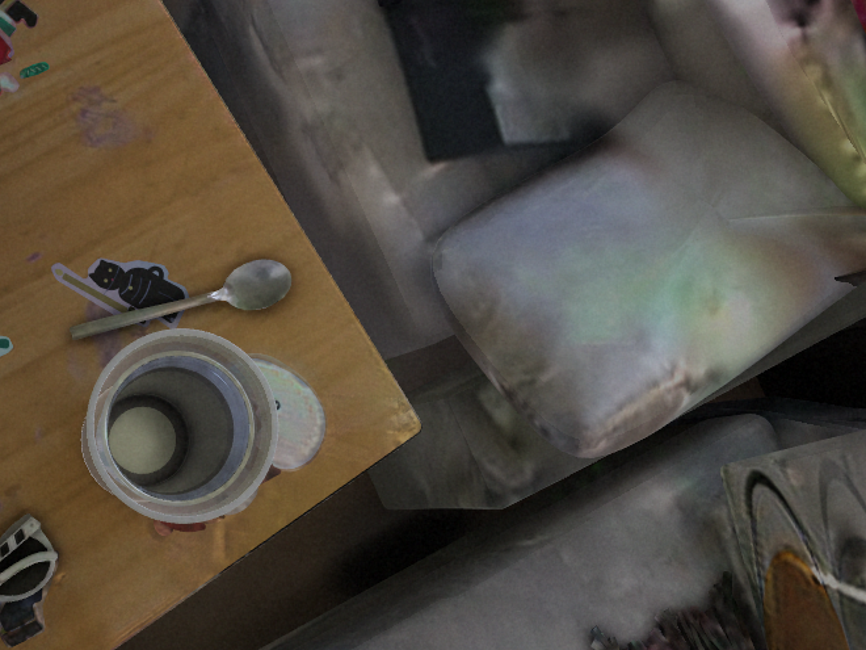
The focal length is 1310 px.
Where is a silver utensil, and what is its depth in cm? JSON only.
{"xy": [236, 290], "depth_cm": 96.0}
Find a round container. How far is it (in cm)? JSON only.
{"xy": [201, 412], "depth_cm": 89.2}
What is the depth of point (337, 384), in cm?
97.7
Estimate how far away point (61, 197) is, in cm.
92.5
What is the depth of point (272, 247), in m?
0.98
